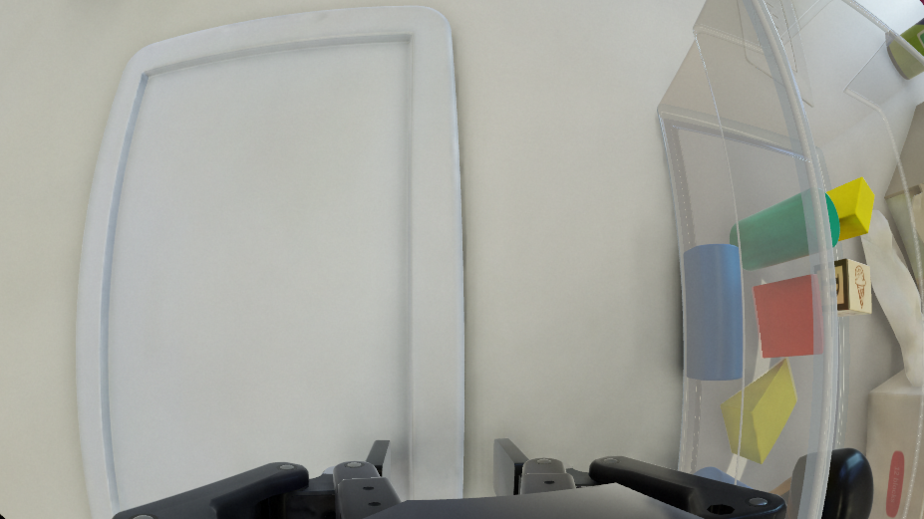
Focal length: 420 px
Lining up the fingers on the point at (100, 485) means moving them 17.9 cm left and 3.2 cm down.
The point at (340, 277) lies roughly 8.9 cm from the fingertips.
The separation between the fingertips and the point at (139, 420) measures 15.1 cm.
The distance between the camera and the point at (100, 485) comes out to 16.6 cm.
